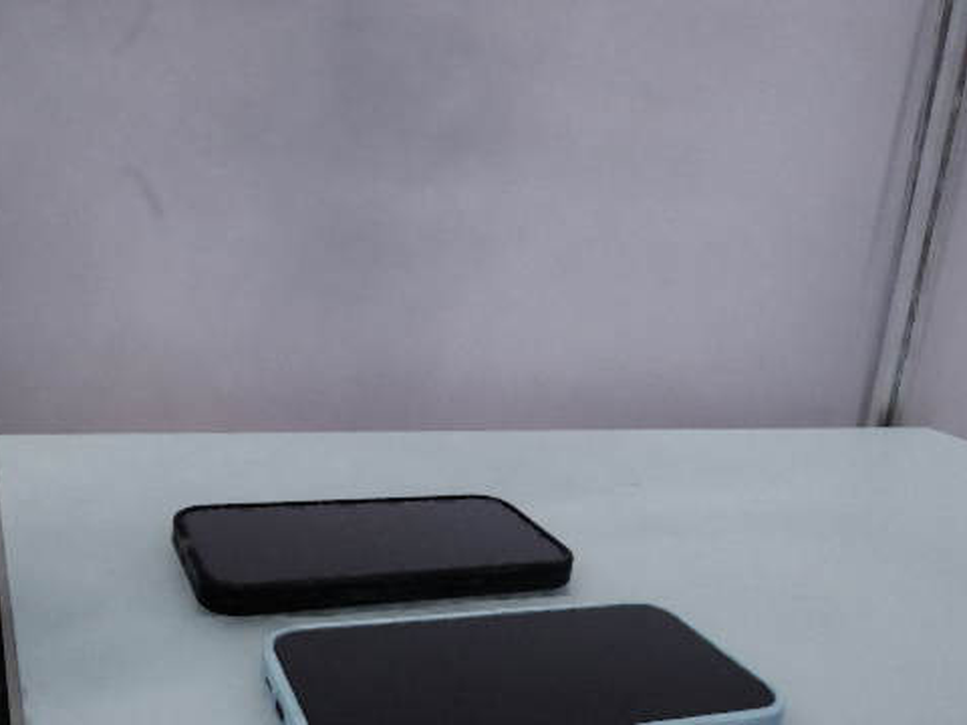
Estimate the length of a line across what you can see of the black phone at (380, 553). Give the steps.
True size ~ 15.5 cm
Edges: (181, 561), (566, 547)
Apparent size = sqrt((566 - 181)**2 + (561 - 547)**2) = 385 px
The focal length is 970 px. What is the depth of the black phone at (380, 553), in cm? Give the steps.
Distance = focal length * true size / apparent size = 970 * 15.5 / 385 = 39.1 cm
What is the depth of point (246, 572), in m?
0.342
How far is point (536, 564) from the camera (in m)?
0.376
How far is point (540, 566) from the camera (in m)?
0.376
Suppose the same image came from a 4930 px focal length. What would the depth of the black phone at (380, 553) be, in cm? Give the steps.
Distance = focal length * true size / apparent size = 4930 * 15.5 / 385 = 198.5 cm
